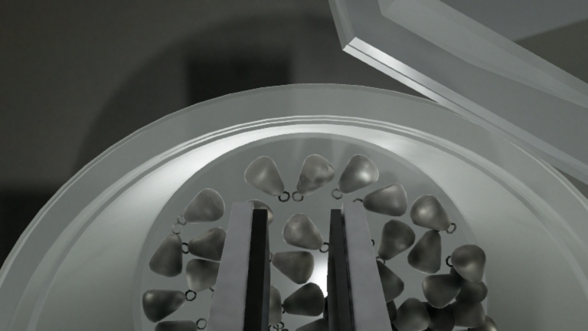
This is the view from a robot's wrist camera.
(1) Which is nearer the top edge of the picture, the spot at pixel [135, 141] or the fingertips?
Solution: the spot at pixel [135, 141]
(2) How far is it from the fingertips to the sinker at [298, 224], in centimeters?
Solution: 2.1
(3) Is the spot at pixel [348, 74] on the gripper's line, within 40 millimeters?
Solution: yep
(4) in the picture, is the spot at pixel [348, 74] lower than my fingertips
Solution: nope
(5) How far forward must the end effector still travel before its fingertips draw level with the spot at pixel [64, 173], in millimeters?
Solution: 33
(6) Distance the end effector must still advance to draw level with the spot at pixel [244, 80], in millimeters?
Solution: 47
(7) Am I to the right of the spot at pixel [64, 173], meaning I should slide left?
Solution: yep
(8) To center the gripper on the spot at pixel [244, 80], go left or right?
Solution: left
